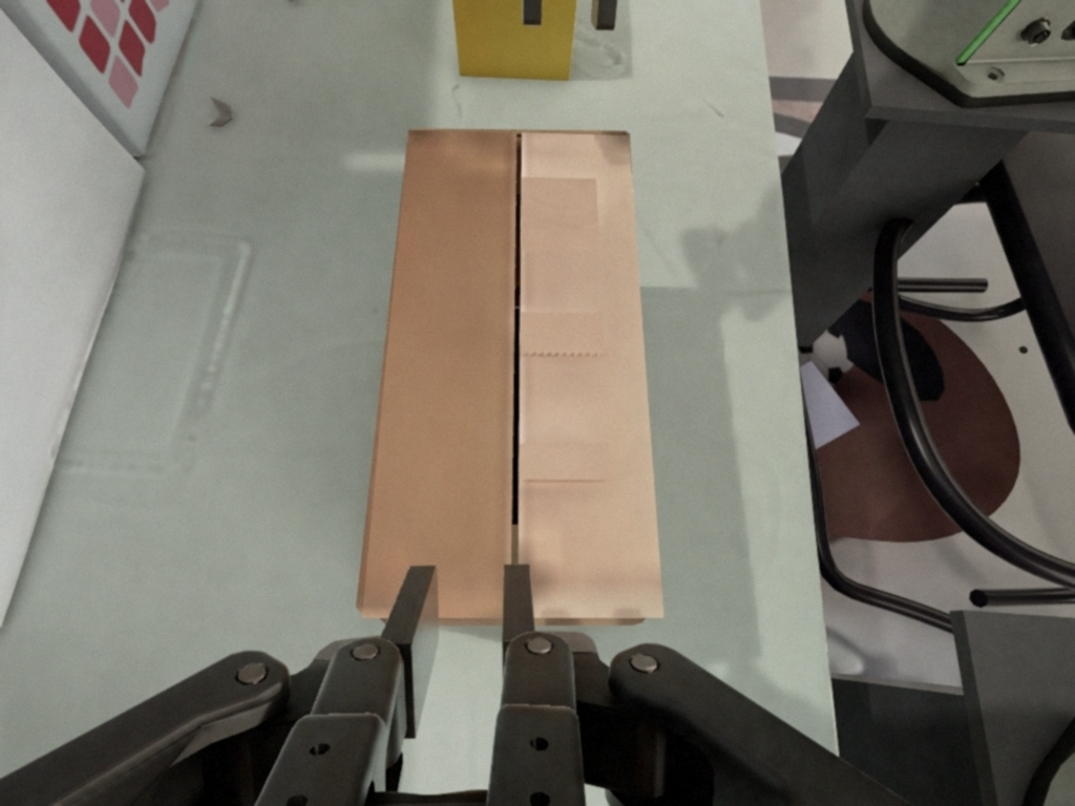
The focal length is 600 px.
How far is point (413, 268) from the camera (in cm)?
25.6
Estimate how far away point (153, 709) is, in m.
0.09
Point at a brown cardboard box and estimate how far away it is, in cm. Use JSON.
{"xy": [465, 256], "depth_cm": 25.9}
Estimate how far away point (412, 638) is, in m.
0.12
